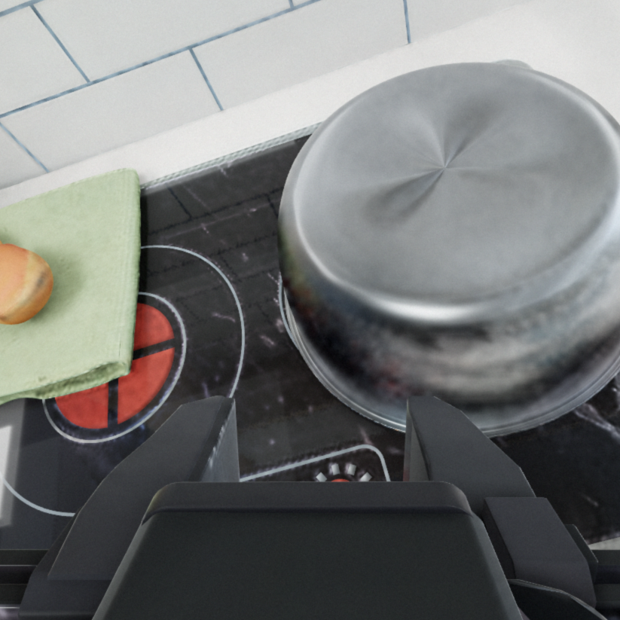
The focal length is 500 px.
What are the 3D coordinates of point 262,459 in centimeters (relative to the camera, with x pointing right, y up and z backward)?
(-1.5, -4.8, -16.1)

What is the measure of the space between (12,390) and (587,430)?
19.5cm

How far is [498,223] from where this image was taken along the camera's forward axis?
120mm

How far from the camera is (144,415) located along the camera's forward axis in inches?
7.11

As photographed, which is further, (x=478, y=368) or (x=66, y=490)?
(x=66, y=490)

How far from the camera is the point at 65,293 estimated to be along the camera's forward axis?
0.210 m

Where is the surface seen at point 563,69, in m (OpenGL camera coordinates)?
(0.109, 0.103, -0.210)

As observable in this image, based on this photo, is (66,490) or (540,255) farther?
(66,490)

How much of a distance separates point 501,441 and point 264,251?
0.112 m

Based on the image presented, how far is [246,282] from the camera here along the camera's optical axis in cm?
19.6

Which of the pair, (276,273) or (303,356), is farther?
(276,273)

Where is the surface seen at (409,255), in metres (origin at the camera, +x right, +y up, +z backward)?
(0.024, 0.014, -0.122)

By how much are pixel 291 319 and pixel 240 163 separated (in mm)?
90

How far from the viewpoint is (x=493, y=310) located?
0.111 metres

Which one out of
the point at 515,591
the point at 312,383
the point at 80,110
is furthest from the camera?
the point at 80,110

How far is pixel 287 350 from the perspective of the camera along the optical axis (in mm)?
177

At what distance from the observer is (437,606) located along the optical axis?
0.101ft

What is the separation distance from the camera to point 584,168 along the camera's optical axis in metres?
0.120

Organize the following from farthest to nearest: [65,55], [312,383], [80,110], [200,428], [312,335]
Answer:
[80,110], [65,55], [312,383], [312,335], [200,428]

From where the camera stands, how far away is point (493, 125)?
134 mm

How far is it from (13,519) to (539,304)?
18.0 cm

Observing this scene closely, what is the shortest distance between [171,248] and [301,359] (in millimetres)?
82

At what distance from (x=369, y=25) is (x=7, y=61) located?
161 millimetres
